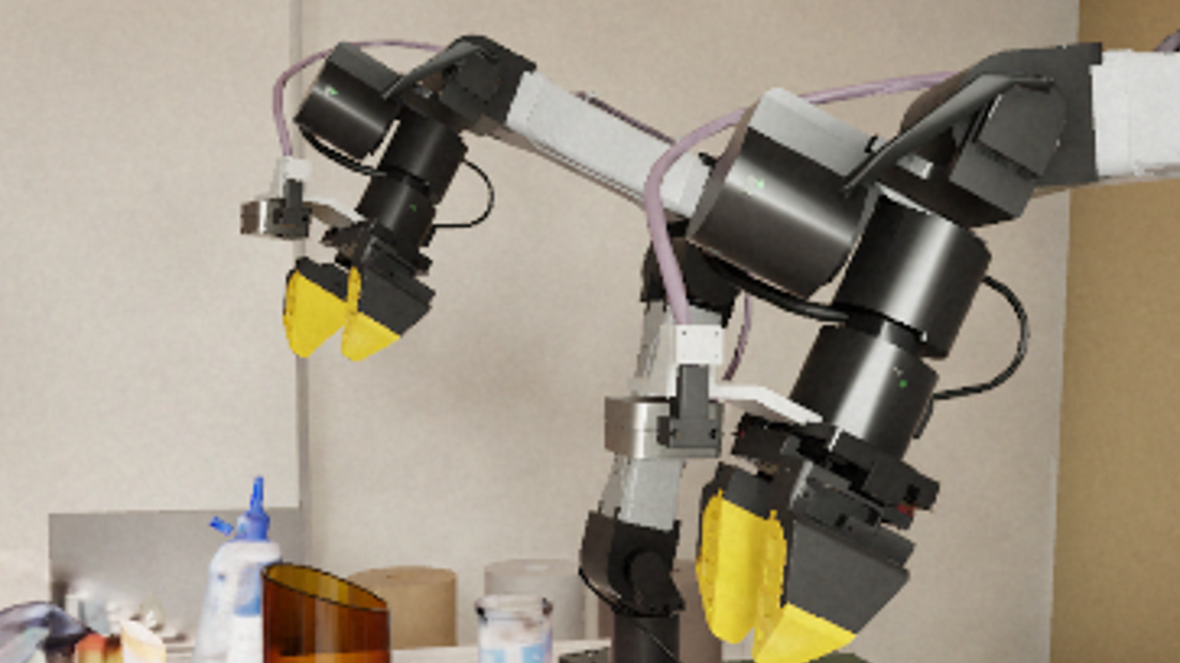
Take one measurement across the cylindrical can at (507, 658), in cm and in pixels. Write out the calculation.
Physical span: about 5.7 cm
Edges: (477, 658), (552, 658)
Span in pixels = 552 - 477 = 75 px
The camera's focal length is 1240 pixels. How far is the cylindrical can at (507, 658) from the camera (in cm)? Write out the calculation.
Depth = focal length * physical span / span in pixels = 1240 * 5.7 / 75 = 94.2 cm
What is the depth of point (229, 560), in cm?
111.3
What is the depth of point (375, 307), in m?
0.892
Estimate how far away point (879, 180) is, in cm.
54.2
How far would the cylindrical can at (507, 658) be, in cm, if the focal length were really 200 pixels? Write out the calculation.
Depth = focal length * physical span / span in pixels = 200 * 5.7 / 75 = 15.2 cm
